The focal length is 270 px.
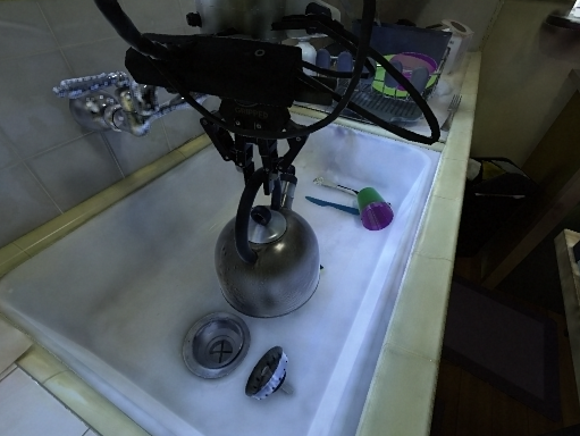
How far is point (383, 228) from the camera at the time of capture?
2.247 ft

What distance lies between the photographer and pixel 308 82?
19.6 centimetres

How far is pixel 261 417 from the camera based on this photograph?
0.406 metres

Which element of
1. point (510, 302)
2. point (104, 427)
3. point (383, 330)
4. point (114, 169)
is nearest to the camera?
point (104, 427)

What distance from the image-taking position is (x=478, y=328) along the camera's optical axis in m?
1.242

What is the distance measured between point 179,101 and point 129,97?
8.2 centimetres

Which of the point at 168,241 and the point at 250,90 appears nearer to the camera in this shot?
the point at 250,90

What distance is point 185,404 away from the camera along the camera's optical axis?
1.362ft

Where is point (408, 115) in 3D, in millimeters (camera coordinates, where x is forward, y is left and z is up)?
(715, -315, 270)

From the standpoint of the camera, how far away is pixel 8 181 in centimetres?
38.2

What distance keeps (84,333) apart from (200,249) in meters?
0.244

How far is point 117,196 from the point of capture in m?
0.500

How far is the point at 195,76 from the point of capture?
208 millimetres

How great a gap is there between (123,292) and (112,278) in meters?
0.036

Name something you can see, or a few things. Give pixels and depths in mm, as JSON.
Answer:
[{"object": "purple cup", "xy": [372, 217], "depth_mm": 711}, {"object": "steel kettle", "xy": [274, 287], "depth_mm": 413}, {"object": "sink drain strainer", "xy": [270, 365], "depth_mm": 454}, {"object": "faucet lever", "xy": [83, 89], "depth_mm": 337}]

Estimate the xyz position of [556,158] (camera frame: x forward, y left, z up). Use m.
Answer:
(1.166, -1.198, 0.266)

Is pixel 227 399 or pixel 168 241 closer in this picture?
pixel 227 399

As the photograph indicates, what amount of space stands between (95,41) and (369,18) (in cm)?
44.9
